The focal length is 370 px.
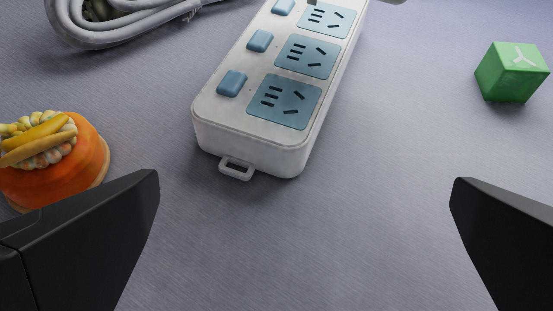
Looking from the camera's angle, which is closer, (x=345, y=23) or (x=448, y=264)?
(x=448, y=264)

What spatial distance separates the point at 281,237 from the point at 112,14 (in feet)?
0.677

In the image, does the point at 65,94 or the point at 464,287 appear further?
the point at 65,94

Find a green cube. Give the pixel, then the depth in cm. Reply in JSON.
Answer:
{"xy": [506, 72], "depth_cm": 23.6}

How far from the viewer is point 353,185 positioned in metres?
0.214

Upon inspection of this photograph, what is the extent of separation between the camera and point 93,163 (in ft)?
0.647

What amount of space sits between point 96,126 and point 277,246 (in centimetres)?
13.8

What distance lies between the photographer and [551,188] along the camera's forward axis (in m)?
0.218

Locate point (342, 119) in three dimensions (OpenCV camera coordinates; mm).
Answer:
(44, -24, 243)

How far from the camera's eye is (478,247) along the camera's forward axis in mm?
94

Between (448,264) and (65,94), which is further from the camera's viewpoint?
(65,94)

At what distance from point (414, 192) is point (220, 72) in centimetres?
13.3

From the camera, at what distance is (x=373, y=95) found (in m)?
0.257

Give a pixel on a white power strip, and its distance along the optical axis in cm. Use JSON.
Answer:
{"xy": [302, 49], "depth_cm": 23.5}

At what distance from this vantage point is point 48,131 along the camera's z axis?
0.579ft

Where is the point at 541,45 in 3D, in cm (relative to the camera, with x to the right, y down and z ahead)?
(21.3, -8.8, 29.6)

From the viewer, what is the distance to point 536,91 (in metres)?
0.265

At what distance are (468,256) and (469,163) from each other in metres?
0.062

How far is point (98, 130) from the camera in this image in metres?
0.231
